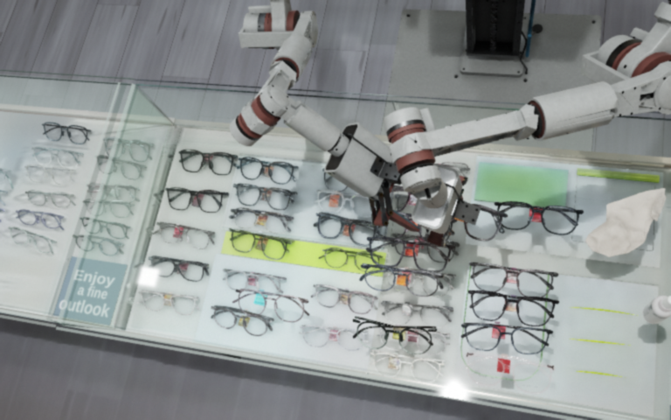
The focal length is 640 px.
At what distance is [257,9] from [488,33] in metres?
0.771

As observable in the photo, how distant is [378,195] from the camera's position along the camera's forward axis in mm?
1001

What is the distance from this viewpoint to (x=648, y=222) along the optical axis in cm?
108.2

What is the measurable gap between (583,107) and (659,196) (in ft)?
1.358

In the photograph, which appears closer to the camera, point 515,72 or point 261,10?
point 261,10

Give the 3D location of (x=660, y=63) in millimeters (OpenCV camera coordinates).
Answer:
(411, -185, 816)

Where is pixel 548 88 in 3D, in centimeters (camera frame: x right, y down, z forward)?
(57.4, -32.7, 173.8)

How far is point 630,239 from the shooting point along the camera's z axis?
1.070 m

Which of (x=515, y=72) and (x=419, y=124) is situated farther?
(x=515, y=72)

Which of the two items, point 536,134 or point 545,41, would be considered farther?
point 545,41

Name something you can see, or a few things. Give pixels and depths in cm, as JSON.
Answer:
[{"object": "black eyeglass frames", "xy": [539, 314], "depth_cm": 105.2}, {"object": "clear pink eyeglass frames", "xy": [488, 370], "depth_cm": 103.8}, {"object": "off-white cloth", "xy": [629, 215], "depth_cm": 108.9}]

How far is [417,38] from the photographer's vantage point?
1.872 meters

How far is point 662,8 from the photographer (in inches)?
31.96

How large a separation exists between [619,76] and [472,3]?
80.5 cm

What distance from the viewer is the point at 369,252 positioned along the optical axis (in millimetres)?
1154

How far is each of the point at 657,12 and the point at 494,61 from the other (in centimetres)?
97.5

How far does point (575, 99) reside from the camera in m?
0.771

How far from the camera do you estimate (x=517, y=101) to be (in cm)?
174.4
